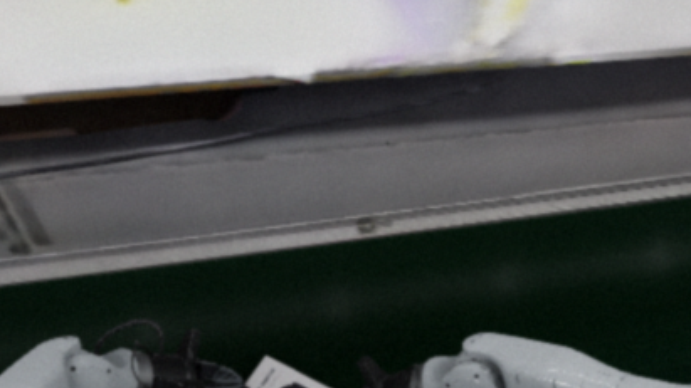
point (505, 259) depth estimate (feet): 4.2
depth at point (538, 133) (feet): 4.1
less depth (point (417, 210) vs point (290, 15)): point (290, 15)
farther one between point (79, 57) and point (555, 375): point (79, 57)
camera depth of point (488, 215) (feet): 4.4
